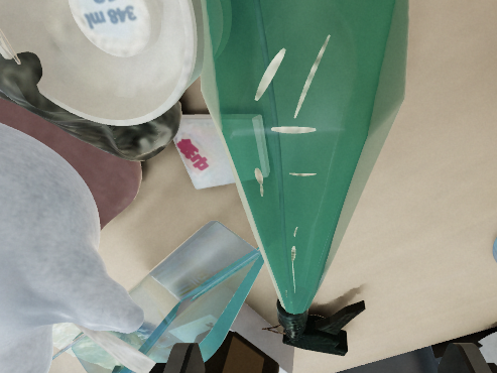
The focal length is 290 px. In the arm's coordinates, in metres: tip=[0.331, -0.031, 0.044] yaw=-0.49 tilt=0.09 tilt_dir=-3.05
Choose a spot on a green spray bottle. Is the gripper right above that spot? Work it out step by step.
Green spray bottle: at (282, 57)
Where the gripper would land: (321, 233)
Gap right in the picture ≈ -0.017 m
Gap up in the picture ≈ 0.087 m
Picture right, in the arm's axes = (cos(yaw), sin(yaw)) = (cos(-0.49), sin(-0.49)) = (0.882, -0.471)
Picture up, in the arm's axes = (-sin(yaw), cos(yaw)) = (0.471, 0.882)
Move = gap right × picture right + gap up × picture up = -0.017 × (0.882, -0.471) + 0.087 × (0.471, 0.882) = (0.026, 0.085) m
Target = tip + move = (0.331, -0.031) + (0.026, 0.085) = (0.357, 0.054) m
Length of the move = √(0.026² + 0.085²) = 0.089 m
Lined up (within 0.02 m)? 0.089 ≥ 0.02, so no
